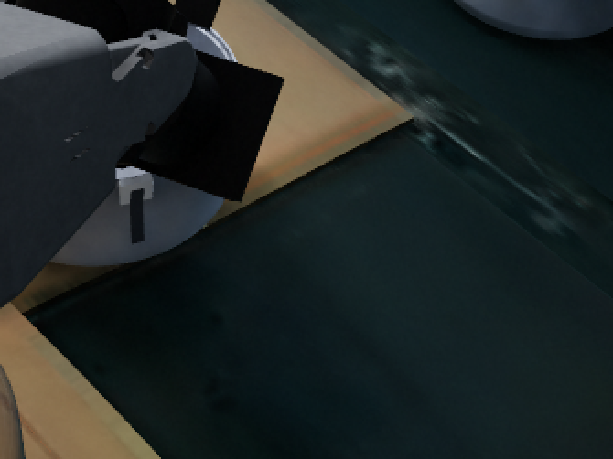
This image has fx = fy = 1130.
I need to know which is nearer the camera, pixel (350, 191) or pixel (577, 33). Return JSON.
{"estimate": "pixel (350, 191)"}
What's the camera's distance to pixel (262, 224) in cm? Return JSON.
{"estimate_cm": 70.0}
What's the distance from my viewpoint to pixel (511, 203) in cm? Return JSON.
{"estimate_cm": 72.8}
depth of pixel (405, 432)
Measure in cm. Return JSON.
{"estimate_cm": 60.6}
How much distance separates the camera from pixel (573, 368) in cm? Return JSON.
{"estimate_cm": 64.3}
Tell me how far into the scene pixel (363, 284) sits, measured from the camera. Measure in cm. Return JSON.
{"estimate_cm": 67.3}
